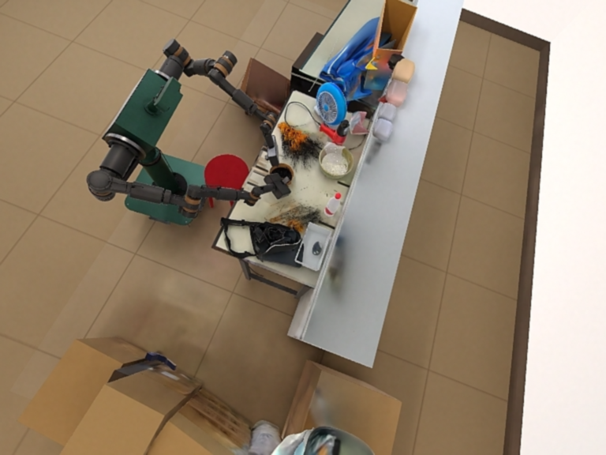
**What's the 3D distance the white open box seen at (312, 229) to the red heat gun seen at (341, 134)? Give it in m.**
The estimated distance from the red heat gun seen at (341, 134) to the white open box seen at (312, 229) is 0.58 m.

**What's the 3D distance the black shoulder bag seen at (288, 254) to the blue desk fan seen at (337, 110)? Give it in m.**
The estimated distance from the blue desk fan seen at (337, 110) to the black shoulder bag seen at (288, 254) is 0.91 m.

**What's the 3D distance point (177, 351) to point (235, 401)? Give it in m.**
The estimated distance from point (235, 401) to point (177, 351) is 0.53 m.

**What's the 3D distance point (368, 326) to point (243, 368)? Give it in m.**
The estimated distance from point (243, 368) to point (368, 326) is 1.17 m.

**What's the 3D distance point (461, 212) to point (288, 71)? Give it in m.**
The estimated distance from point (288, 71) to point (461, 212) is 2.21 m.

